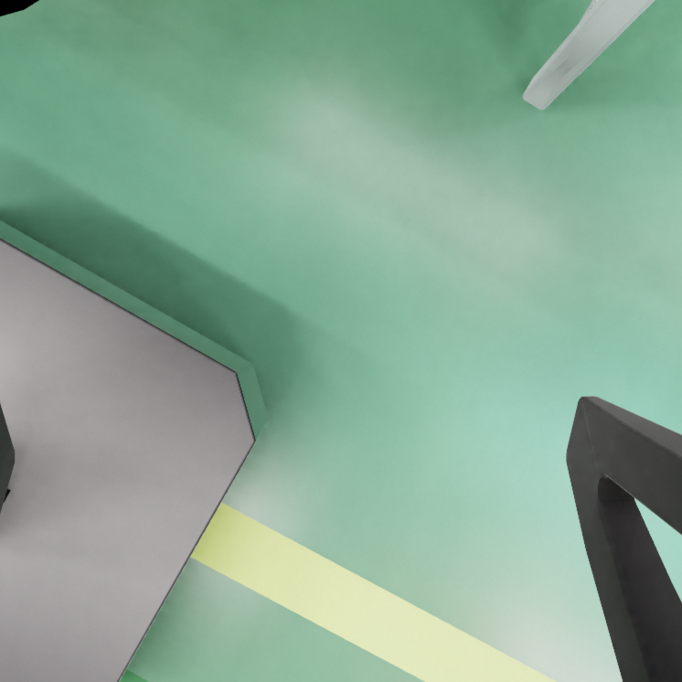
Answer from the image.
How far is the spot at (233, 516) from where the picture was taken? In cm, please. Reply in plain English.
Answer: Seen from the camera, the spot at (233, 516) lies at a depth of 111.9 cm.
The spot at (677, 77) is how far from the camera? In cm, please. Reply in plain English.
Answer: Looking through the camera, the spot at (677, 77) is about 112.6 cm away.
checking depth order, the spot at (633, 263) or the spot at (585, 488) nearer the camera? Reply in plain English.
Answer: Looking at the spot at (633, 263) and the spot at (585, 488), what sits nearer the lens is the spot at (585, 488).
How far away from the viewer does the spot at (469, 425) sit? In cm, please. Reply in plain English.
Answer: The estimated depth of the spot at (469, 425) from the camera is 112.7 cm.
How far is the spot at (407, 491) from me, looking through this camera? In cm, please. Reply in plain English.
Answer: The distance between the lens and the spot at (407, 491) is 112.6 cm.
Give me the range from the camera to the spot at (232, 265). In cm, please. Reply in plain English.
Answer: The scene depth at the spot at (232, 265) is 111.3 cm.
Measure the straight-line distance from the spot at (585, 488) to the spot at (633, 263). In cm, please. Reply in plain English.
Answer: distance from the spot at (585, 488) to the spot at (633, 263) is roughly 109.8 cm
